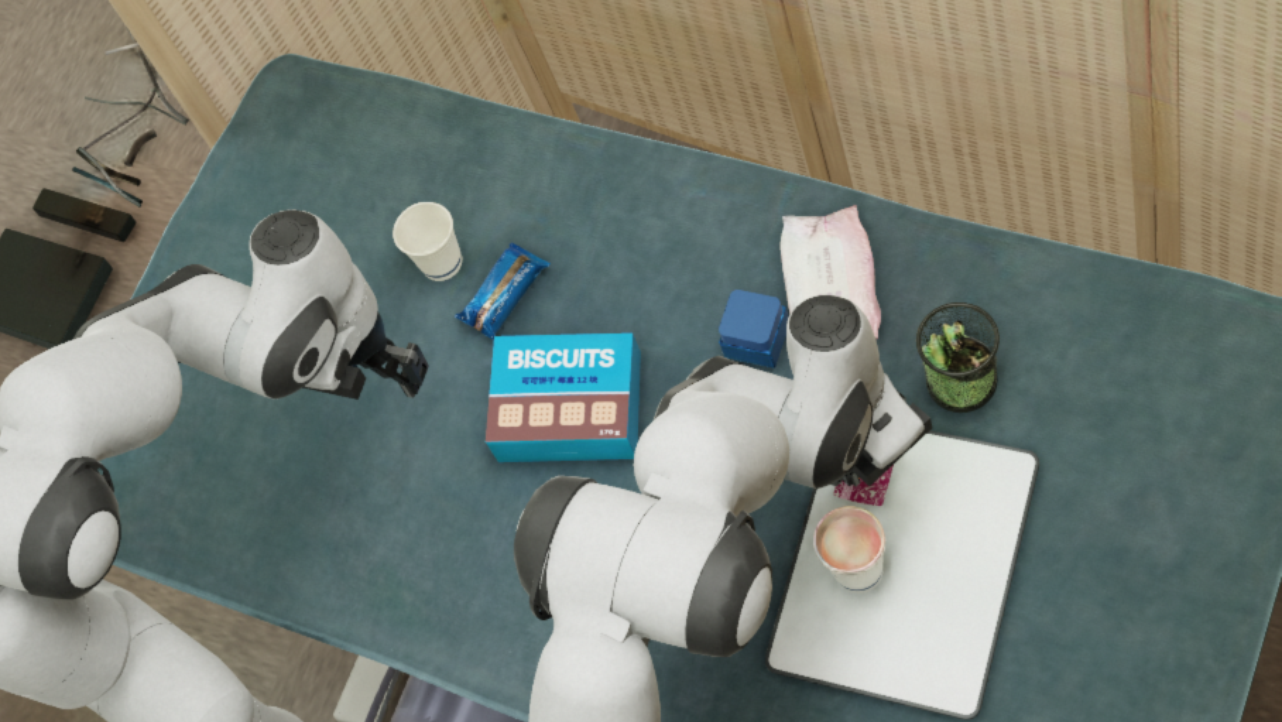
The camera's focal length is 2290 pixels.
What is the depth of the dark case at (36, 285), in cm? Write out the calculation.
Real size ~ 17.2 cm
Edges: (18, 338), (52, 241)
Apparent size = sqrt((52 - 18)**2 + (338 - 241)**2) = 103 px
Distance from the camera = focal length * real size / apparent size = 2290 * 17.2 / 103 = 382.4 cm
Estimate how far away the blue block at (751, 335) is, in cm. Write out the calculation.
Real size ~ 8.1 cm
Edges: (746, 361), (760, 294)
Apparent size = sqrt((760 - 746)**2 + (361 - 294)**2) = 68 px
Distance from the camera = focal length * real size / apparent size = 2290 * 8.1 / 68 = 272.8 cm
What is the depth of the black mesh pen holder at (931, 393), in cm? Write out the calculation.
Real size ~ 8.0 cm
Edges: (920, 357), (996, 357)
Apparent size = 996 - 920 = 76 px
Distance from the camera = focal length * real size / apparent size = 2290 * 8.0 / 76 = 241.1 cm
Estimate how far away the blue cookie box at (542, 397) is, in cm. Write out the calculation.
Real size ~ 17.2 cm
Edges: (488, 397), (639, 397)
Apparent size = 639 - 488 = 151 px
Distance from the camera = focal length * real size / apparent size = 2290 * 17.2 / 151 = 260.8 cm
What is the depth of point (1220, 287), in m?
2.533
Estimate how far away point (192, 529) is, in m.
2.677
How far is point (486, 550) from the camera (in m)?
2.579
